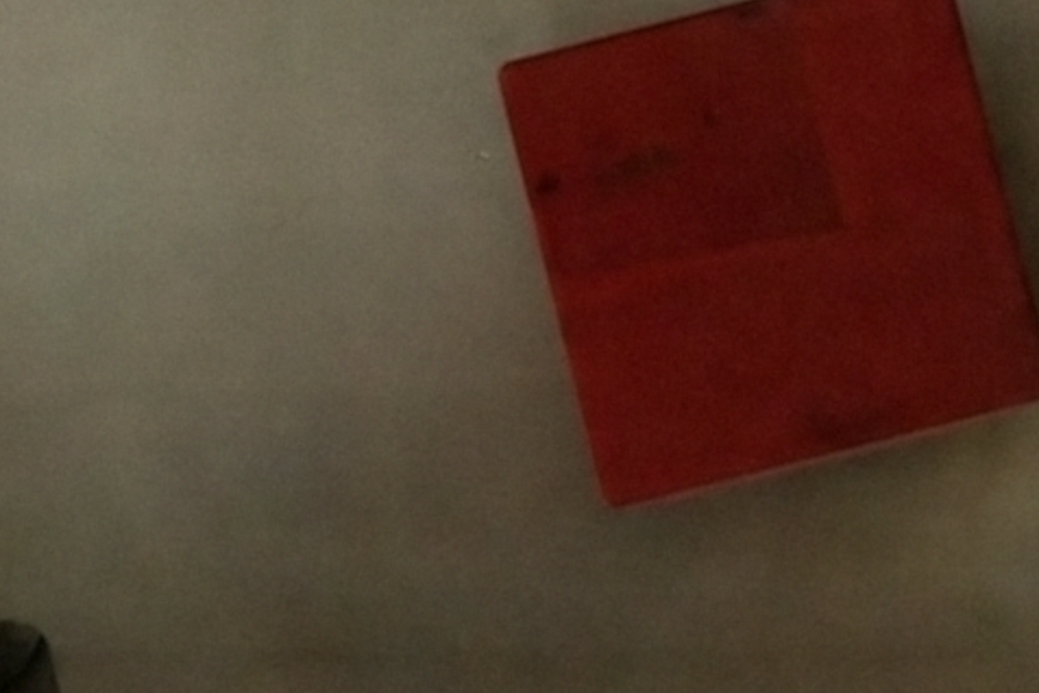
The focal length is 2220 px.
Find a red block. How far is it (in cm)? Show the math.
Location: (706, 205)
Endpoints: (718, 6), (835, 461)
Size in the image = √((835 − 718)² + (461 − 6)²) = 470 px
Real size ≈ 5.0 cm
Depth = focal length × real size / size in the image = 2220 × 5.0 / 470 = 23.6 cm
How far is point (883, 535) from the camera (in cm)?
28.4
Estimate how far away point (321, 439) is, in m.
0.286
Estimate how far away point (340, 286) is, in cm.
28.6
